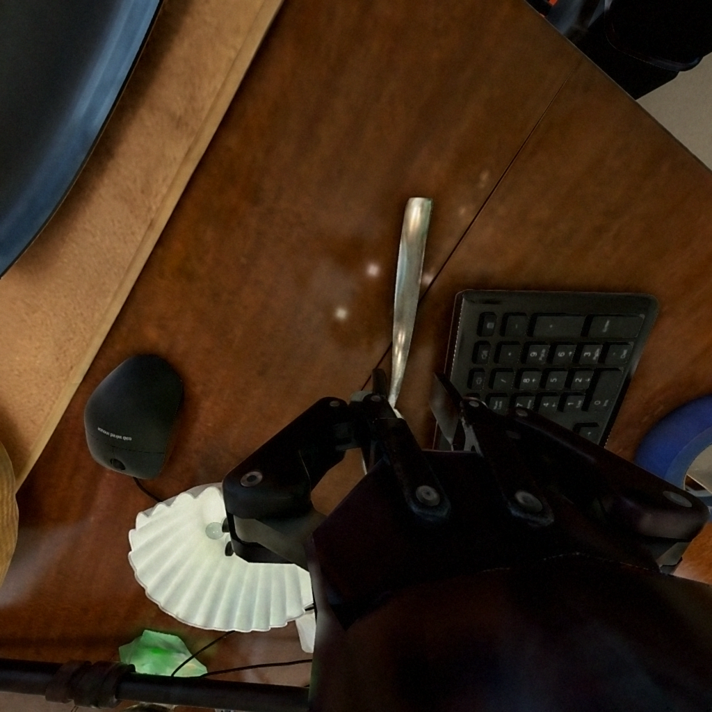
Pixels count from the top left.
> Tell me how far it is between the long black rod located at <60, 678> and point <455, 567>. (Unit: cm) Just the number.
51.2
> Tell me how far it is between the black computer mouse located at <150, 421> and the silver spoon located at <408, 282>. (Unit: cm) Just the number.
20.7
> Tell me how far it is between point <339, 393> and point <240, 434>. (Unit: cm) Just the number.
9.4
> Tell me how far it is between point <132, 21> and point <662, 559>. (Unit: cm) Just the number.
28.9
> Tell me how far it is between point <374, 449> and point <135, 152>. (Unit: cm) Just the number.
21.1
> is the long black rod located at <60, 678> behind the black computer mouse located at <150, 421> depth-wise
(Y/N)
Y
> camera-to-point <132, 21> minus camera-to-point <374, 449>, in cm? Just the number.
2.9
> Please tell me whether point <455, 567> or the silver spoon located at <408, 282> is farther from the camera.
silver spoon located at <408, 282>
